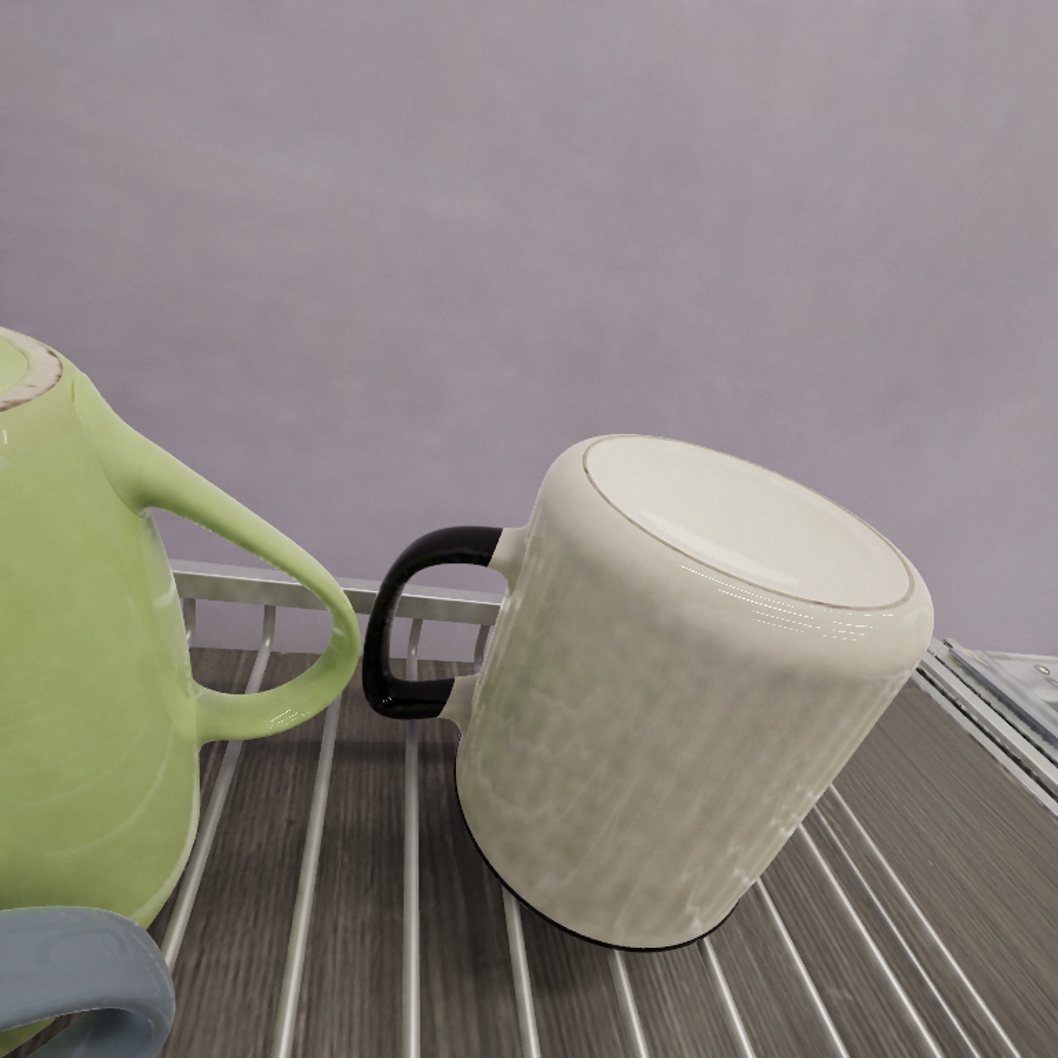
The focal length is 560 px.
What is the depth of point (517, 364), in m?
0.255
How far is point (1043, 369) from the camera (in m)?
0.318
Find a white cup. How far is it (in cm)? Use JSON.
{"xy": [791, 627], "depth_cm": 8.9}
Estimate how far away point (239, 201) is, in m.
0.205
